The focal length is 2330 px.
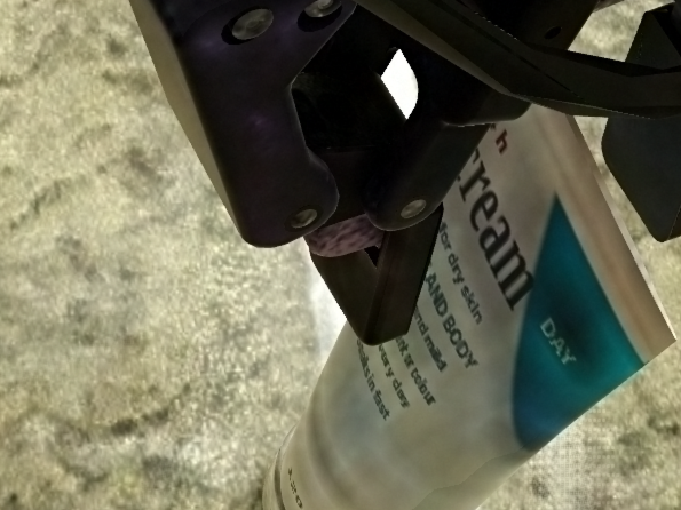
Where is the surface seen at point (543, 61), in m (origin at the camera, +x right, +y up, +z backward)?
(0.017, 0.016, -0.197)

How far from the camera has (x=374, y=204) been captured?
0.32 meters

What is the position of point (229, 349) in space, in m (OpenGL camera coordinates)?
(-0.025, -0.021, -0.529)

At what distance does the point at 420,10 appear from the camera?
0.19 metres

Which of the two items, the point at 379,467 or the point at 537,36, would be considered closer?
the point at 537,36

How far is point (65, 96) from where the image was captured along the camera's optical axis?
0.55 meters

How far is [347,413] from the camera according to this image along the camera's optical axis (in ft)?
1.45

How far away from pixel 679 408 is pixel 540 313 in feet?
0.61

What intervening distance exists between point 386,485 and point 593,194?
4.52 inches

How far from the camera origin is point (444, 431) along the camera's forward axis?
1.344ft

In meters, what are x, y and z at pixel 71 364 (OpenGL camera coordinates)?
(-0.060, -0.024, -0.521)

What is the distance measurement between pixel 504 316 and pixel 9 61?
20.5 cm

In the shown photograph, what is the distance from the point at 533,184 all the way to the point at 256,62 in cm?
9.2

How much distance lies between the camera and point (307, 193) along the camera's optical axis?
1.008 feet

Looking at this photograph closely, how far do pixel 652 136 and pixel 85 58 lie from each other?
0.699 feet

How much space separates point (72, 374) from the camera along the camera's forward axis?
520 millimetres

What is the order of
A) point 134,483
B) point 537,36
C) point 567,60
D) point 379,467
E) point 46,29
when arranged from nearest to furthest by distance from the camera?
point 567,60
point 537,36
point 379,467
point 134,483
point 46,29

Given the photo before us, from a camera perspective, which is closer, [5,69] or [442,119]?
[442,119]

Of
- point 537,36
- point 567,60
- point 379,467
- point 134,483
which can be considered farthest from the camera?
point 134,483

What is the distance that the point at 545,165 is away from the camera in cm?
35.5

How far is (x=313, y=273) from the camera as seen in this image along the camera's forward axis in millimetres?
540
